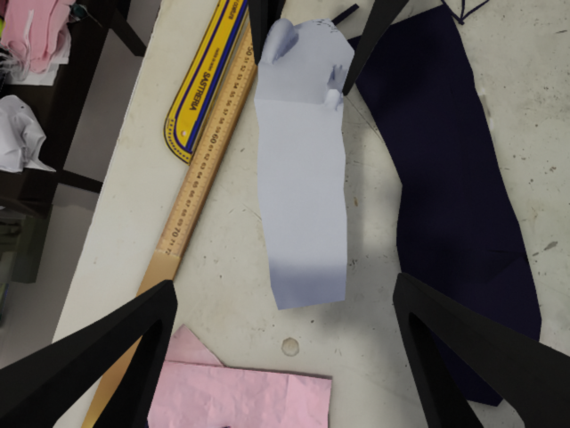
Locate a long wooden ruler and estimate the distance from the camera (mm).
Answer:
[208, 152], 297 mm

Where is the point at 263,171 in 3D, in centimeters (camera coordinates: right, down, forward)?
(-1.2, -2.3, 15.8)

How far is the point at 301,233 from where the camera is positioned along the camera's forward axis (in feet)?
0.564

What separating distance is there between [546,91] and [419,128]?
133 mm

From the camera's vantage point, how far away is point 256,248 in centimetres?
29.0

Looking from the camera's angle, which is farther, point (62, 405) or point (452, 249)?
point (452, 249)

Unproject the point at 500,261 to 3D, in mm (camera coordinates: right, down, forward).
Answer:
(203, 45, 275)

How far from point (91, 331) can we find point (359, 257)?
0.797 feet

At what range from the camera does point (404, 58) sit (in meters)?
0.302

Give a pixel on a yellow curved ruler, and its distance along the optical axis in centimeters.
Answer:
(199,95), 30.8 centimeters

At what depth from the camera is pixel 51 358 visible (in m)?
0.064

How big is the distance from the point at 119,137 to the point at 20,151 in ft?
2.769

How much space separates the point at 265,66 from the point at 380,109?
172 millimetres

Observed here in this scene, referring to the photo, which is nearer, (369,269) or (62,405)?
(62,405)

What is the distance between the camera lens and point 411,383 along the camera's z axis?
269 millimetres

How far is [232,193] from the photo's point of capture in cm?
29.8

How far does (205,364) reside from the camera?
0.278 m

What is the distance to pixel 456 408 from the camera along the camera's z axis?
0.284 ft

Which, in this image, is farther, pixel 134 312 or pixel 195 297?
pixel 195 297
